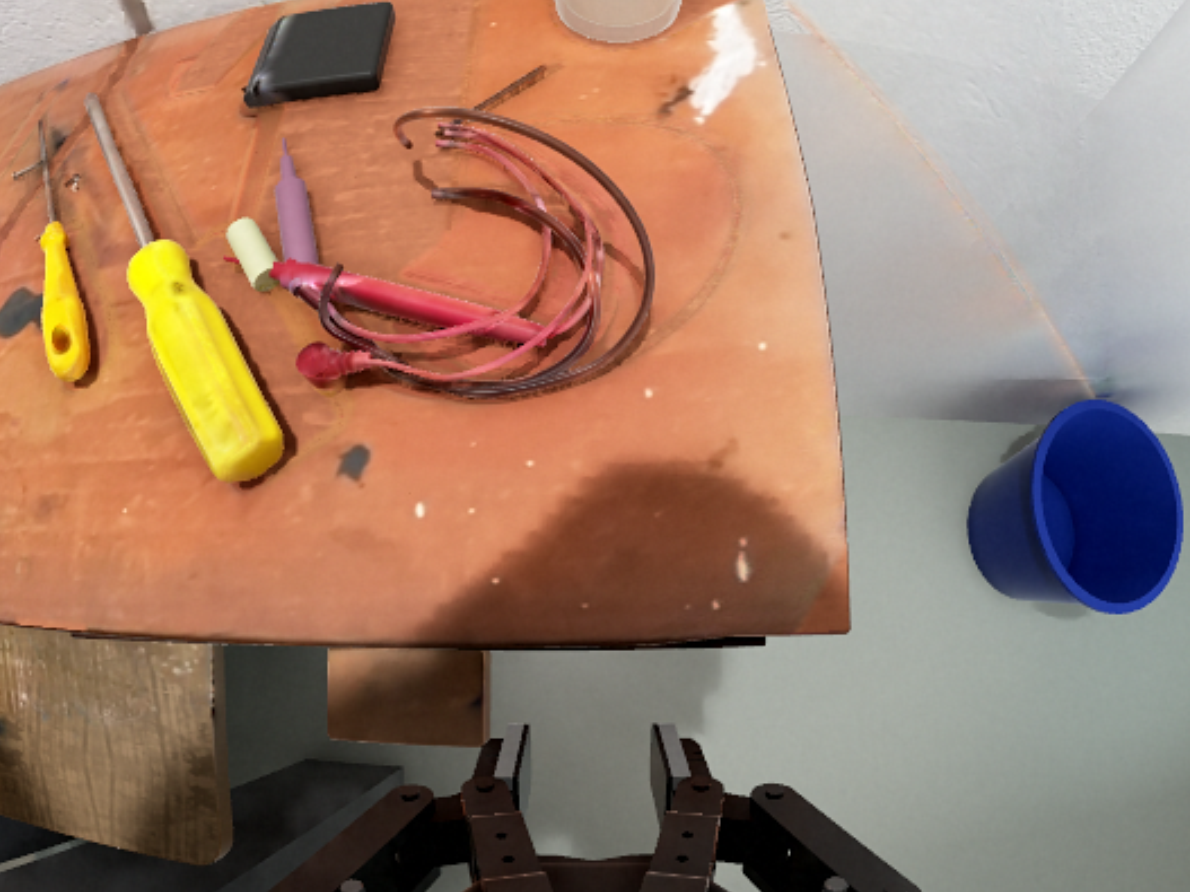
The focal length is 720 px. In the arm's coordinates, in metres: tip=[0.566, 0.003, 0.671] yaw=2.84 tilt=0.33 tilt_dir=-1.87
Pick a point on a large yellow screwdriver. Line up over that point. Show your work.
Large yellow screwdriver: pixel (235, 443)
Spot straight below the gripper: (584, 667)
Gap right in the picture ≈ -0.109 m
Gap up in the picture ≈ 0.093 m
Picture right, in the arm's axes = (cos(yaw), sin(yaw)) = (cos(2.84), sin(2.84)) = (-0.955, 0.297)
Picture up, in the arm's axes = (-sin(yaw), cos(yaw)) = (-0.297, -0.955)
Move = gap right × picture right + gap up × picture up = -0.109 × (-0.955, 0.297) + 0.093 × (-0.297, -0.955) = (0.076, -0.121) m
New position = tip + move = (0.566, 0.003) + (0.076, -0.121) = (0.642, -0.118) m
Distance to move = √(0.076² + (-0.121)²) = 0.143 m
Already lined up (within 0.02 m)? 0.143 ≥ 0.02, so no
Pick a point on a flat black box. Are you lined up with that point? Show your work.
Flat black box: pixel (351, 32)
Spot straight below the gripper: (584, 667)
Gap right in the picture ≈ -0.104 m
Gap up in the picture ≈ 0.285 m
Picture right, in the arm's axes = (cos(yaw), sin(yaw)) = (cos(2.84), sin(2.84)) = (-0.955, 0.297)
Picture up, in the arm's axes = (-sin(yaw), cos(yaw)) = (-0.297, -0.955)
Move = gap right × picture right + gap up × picture up = -0.104 × (-0.955, 0.297) + 0.285 × (-0.297, -0.955) = (0.015, -0.303) m
New position = tip + move = (0.566, 0.003) + (0.015, -0.303) = (0.581, -0.300) m
Distance to move = √(0.015² + (-0.303)²) = 0.303 m
Lined up (within 0.02 m)? 0.303 ≥ 0.02, so no
